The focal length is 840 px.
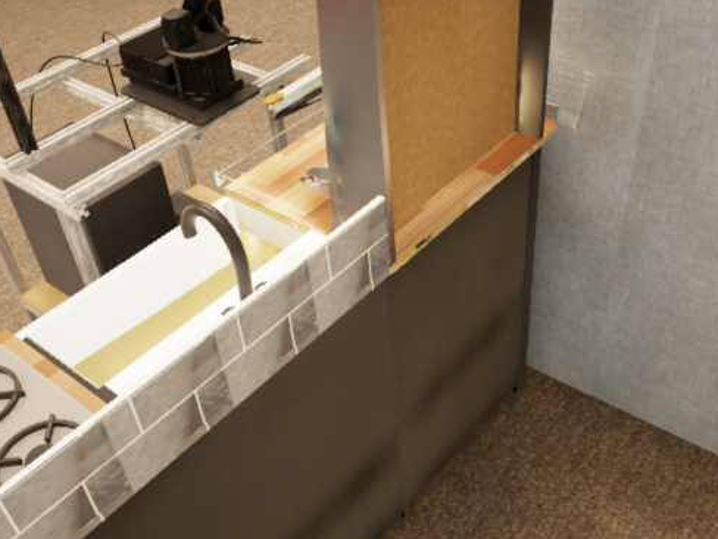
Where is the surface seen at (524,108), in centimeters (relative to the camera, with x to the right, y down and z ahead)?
(22.6, -22.0, 114.3)

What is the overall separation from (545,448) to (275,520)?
0.57 meters

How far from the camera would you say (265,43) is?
8.799 ft

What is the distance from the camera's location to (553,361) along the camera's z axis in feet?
4.89

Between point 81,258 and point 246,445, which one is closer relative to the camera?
point 246,445

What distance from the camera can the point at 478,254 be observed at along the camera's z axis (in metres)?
1.16

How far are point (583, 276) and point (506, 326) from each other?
0.15 m

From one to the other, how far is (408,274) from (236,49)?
65.0 cm

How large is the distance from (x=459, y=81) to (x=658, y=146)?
0.33 m

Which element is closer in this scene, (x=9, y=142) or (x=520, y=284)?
(x=520, y=284)

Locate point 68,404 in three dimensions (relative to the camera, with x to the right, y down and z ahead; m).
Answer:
(-0.291, 0.135, 0.842)

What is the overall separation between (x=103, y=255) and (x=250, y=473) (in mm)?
553

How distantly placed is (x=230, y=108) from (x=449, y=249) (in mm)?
428

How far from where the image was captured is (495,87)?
42.88 inches

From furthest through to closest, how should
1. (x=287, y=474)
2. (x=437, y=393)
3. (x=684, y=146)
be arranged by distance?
(x=437, y=393), (x=684, y=146), (x=287, y=474)

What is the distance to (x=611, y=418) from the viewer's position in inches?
56.35

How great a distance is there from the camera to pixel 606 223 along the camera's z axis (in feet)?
4.17

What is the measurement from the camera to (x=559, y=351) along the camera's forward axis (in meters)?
1.47

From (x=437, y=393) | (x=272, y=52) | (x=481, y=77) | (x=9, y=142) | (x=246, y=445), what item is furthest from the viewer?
(x=272, y=52)

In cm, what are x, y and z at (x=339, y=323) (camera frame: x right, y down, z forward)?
(-2.2, 6.1, 95.0)

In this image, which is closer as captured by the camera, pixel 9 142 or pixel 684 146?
pixel 684 146

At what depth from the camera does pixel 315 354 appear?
3.071ft

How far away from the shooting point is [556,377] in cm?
150.7
